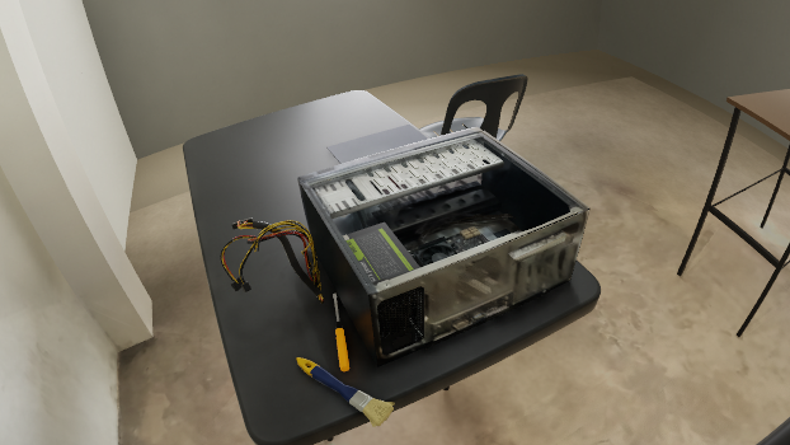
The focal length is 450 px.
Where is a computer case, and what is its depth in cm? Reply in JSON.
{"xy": [464, 266], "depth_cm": 65.3}
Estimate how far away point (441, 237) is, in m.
0.93
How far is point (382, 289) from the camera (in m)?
0.62
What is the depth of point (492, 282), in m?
0.71
